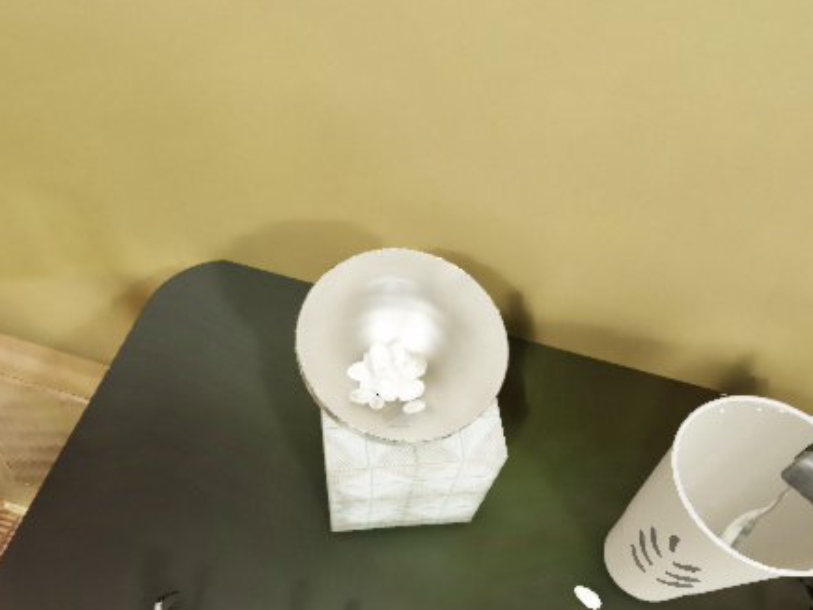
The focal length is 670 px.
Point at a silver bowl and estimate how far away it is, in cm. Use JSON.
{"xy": [413, 288], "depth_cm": 42.4}
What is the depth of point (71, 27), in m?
0.452
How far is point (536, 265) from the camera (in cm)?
50.5
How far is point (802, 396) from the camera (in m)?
0.535
